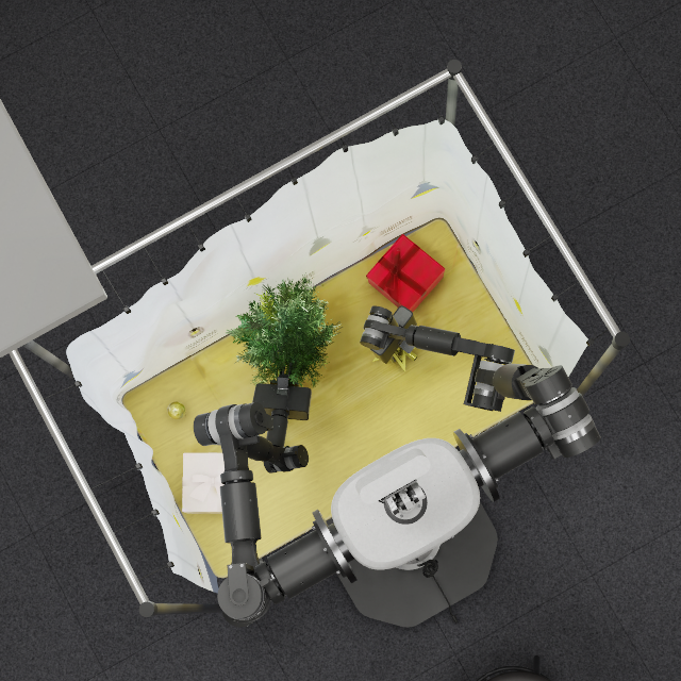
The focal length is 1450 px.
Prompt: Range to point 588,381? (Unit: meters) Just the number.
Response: 3.55

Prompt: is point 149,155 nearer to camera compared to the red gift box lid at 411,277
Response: No

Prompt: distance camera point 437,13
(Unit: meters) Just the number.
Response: 4.95

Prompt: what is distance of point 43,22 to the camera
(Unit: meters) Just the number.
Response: 5.01

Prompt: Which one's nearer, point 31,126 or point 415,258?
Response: point 415,258

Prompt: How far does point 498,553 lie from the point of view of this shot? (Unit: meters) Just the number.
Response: 4.61

